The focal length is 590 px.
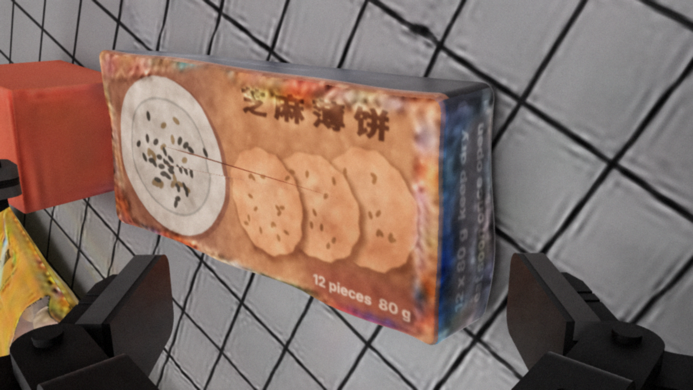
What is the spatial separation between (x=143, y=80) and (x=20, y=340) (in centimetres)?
20.1

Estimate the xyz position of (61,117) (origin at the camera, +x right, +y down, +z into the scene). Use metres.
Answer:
(-0.158, -0.043, 0.326)

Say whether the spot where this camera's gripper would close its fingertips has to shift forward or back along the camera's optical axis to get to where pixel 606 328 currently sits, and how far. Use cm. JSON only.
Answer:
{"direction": "back", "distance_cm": 4.9}

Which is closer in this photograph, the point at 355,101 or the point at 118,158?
the point at 355,101

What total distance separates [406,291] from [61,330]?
0.133 meters

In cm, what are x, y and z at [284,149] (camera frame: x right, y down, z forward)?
(-2.5, -1.8, 23.5)

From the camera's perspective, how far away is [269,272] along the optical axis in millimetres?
257

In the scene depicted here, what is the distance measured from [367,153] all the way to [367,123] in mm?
11

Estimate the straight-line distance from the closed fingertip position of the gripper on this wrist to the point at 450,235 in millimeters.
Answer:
64

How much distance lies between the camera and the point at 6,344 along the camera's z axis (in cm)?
45.3

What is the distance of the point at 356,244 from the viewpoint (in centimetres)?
22.2

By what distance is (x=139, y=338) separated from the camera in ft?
0.413

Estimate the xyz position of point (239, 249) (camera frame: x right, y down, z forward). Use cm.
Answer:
(-4.9, 2.5, 26.9)

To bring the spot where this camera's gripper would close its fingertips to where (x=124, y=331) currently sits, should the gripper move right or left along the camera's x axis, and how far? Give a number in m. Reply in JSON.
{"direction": "left", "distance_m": 0.042}

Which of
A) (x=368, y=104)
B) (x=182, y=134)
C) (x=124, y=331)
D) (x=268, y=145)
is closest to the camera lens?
(x=124, y=331)

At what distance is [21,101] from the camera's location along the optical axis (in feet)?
1.003

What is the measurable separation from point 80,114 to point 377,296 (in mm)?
214

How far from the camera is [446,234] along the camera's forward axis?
20.3cm

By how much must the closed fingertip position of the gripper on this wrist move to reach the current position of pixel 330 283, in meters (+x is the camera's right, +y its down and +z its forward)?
(-0.005, 0.014, 0.083)

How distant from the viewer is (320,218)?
0.231 metres

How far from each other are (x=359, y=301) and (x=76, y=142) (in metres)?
0.206

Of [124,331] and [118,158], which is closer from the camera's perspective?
[124,331]

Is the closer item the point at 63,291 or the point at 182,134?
the point at 182,134

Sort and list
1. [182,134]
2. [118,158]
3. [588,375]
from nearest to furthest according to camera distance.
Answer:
[588,375], [182,134], [118,158]

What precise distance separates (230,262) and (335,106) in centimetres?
10.3

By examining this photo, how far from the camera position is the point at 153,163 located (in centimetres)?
29.6

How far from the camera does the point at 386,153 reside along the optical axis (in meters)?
0.203
